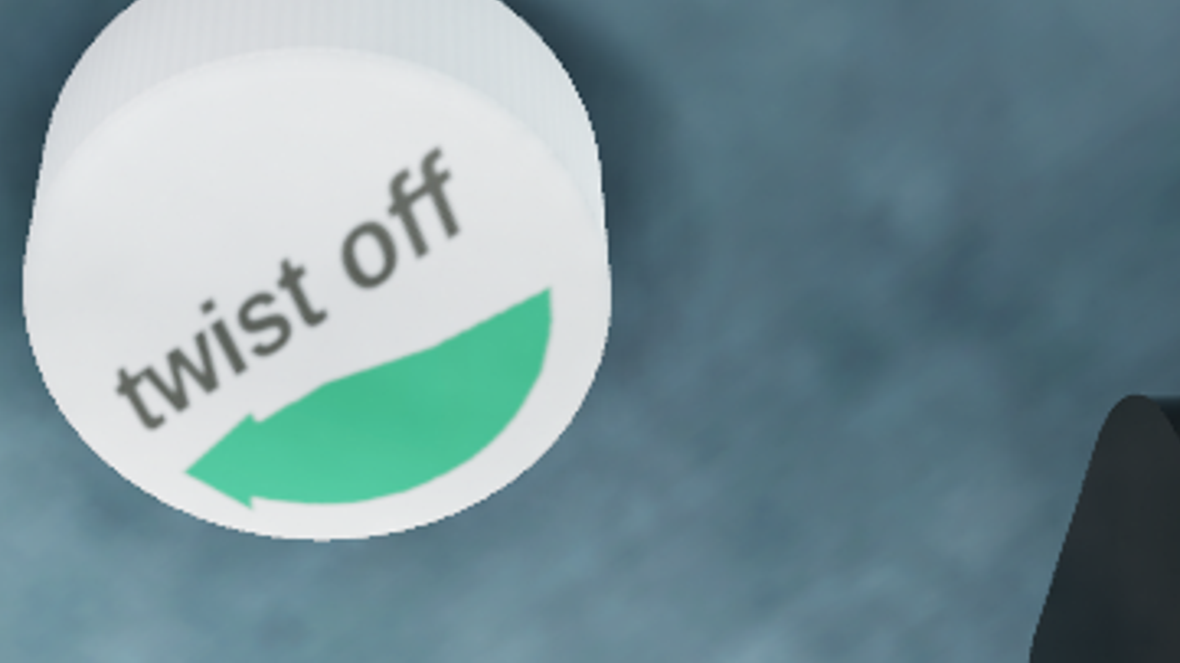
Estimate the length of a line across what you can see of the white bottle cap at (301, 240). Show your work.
Real size ~ 3.0 cm
Edge pixels: (29, 240), (603, 240)
Size in the image = 603 - 29 = 574 px
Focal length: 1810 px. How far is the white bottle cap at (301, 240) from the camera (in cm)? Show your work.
Distance from the camera = focal length * real size / size in the image = 1810 * 3.0 / 574 = 9.5 cm
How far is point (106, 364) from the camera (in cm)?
10.0
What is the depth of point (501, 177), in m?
0.09
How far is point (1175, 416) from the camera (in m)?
0.07
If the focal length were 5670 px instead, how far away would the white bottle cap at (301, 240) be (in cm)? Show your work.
Distance from the camera = focal length * real size / size in the image = 5670 * 3.0 / 574 = 29.6 cm
